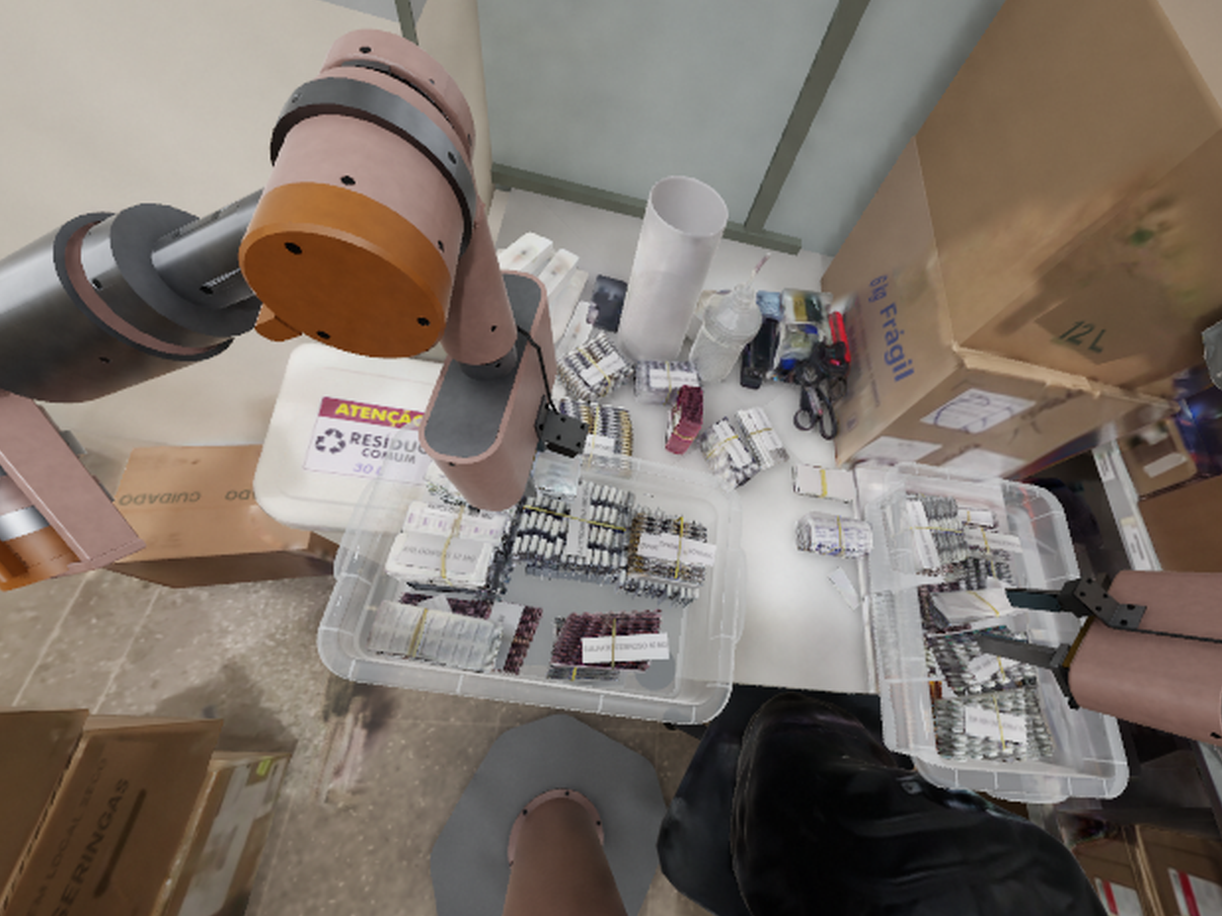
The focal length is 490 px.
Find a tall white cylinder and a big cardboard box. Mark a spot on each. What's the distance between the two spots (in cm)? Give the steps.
Tall white cylinder: at (682, 218), depth ~ 59.8 cm
Big cardboard box: at (958, 415), depth ~ 59.4 cm
Gap in the image plane ~ 41.5 cm
Depth gap = 59.8 - 59.4 = 0.4 cm
Total distance = sqrt(gap in the image plane**2 + depth gap**2) = sqrt(41.5**2 + 0.4**2) = 41.5 cm
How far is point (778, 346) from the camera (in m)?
0.70
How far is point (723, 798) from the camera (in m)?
0.84
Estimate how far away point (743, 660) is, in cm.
60.1
